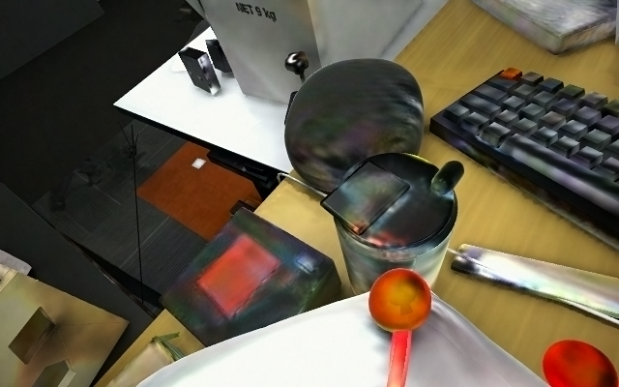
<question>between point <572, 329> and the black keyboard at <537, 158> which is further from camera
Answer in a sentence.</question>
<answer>The black keyboard at <537, 158> is the farther one.</answer>
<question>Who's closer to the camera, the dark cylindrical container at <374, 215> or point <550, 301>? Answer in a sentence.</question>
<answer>The dark cylindrical container at <374, 215> is nearer.</answer>
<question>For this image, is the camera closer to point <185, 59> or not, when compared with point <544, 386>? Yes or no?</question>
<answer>no</answer>
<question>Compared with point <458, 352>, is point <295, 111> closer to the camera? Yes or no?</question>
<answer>no</answer>
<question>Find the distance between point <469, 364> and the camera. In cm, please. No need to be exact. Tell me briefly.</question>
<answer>Maybe 11 centimeters.</answer>
